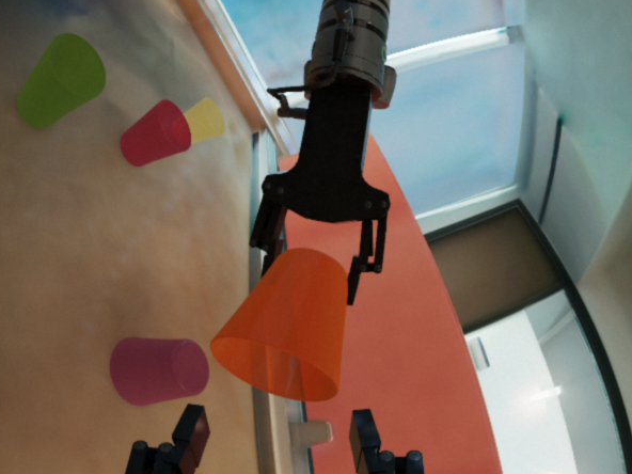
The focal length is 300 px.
How far would my fingertips travel in a straight line to get to the purple cup near (x=180, y=376)? Tell me briefly.
=> Around 158 mm to the purple cup near (x=180, y=376).
How far does the hand need to go straight ahead to be even with the crimson cup near (x=158, y=123)? Tell me briefly.
=> About 242 mm.
Distance-wise, which is closer to the fingertips: the green cup near (x=56, y=77) or the orange red cup near (x=271, y=320)? Answer in a sentence.
=> Go with the orange red cup.
Does the surface at (x=312, y=218) lie closer than 300 mm to the tips of the claw? (Y/N)
=> Y
In this wrist-cam shot, is the crimson cup near (x=158, y=123) on the left or the right side of the fingers? Tell me briefly.
=> left
How far does the arm still need to advance before the fingertips are even with the surface at (x=358, y=75)? Tell me briefly.
=> Around 102 mm forward.
Is the surface at (x=358, y=75) to the gripper's left or to its right? Tell me briefly.
=> Going by the photo, right.
